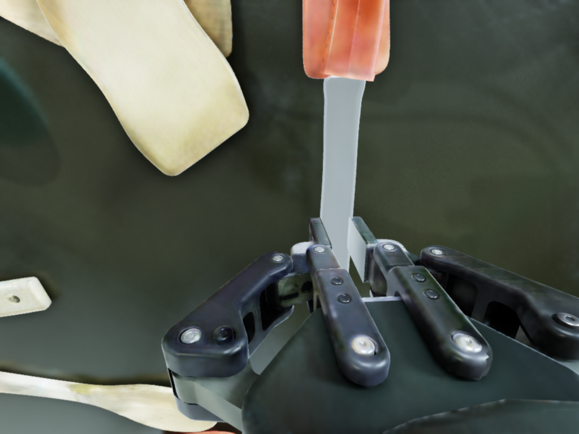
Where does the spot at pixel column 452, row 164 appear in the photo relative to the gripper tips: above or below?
above
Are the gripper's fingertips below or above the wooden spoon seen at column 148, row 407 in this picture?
above
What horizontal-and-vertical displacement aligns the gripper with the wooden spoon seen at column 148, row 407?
left by 158 millimeters, down by 194 millimeters
